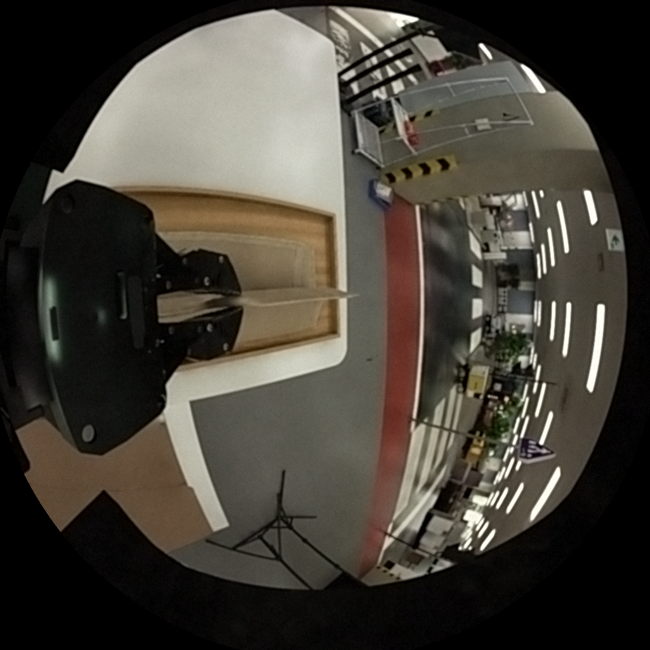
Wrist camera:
Q1. Checking: how far is the point at 258,107 from my camera right now? Report lengths in mm. Return JSON.
A1. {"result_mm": 311}

Q2. Checking: how far is the wooden tray at 258,222 from my camera right now? Report lengths in mm. Return JSON.
A2. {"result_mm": 351}

Q3. Checking: how far is the tripod at 271,549 from my camera right now? Report lengths in mm. Return JSON.
A3. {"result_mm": 1017}

Q4. Checking: how far is the point at 325,159 from my camera right now? Report lengths in mm. Return JSON.
A4. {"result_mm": 443}

